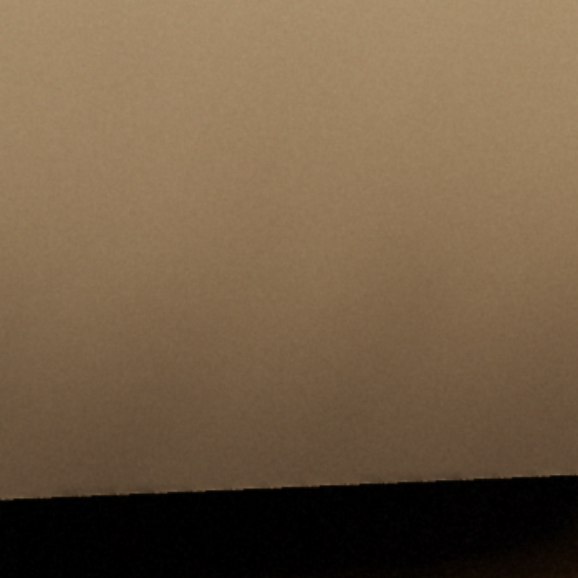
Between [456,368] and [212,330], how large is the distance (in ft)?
0.450

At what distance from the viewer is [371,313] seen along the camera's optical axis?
1.993 metres

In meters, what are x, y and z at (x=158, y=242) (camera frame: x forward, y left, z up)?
(1.917, 0.059, 0.021)

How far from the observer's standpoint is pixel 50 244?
6.223ft

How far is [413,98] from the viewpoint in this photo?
6.261 feet

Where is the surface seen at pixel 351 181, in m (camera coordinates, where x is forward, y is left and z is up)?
(1.931, -0.029, 0.049)

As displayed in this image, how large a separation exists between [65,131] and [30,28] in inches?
2.49

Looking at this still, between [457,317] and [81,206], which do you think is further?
[457,317]

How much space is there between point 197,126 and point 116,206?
0.175ft

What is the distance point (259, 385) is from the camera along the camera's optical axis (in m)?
2.001

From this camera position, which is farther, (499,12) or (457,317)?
(457,317)

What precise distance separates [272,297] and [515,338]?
139 mm

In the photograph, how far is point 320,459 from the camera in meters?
2.049

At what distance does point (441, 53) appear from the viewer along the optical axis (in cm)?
189.5

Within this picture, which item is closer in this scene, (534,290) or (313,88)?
(313,88)

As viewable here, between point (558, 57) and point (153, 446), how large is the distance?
0.273m

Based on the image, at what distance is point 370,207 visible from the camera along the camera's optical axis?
1.946 m

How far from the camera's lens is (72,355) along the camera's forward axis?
1.948m

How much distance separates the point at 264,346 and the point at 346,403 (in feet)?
0.214

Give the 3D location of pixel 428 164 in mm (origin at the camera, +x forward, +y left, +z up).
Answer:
(1939, -64, 57)

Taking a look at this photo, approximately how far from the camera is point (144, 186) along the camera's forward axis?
74.47 inches
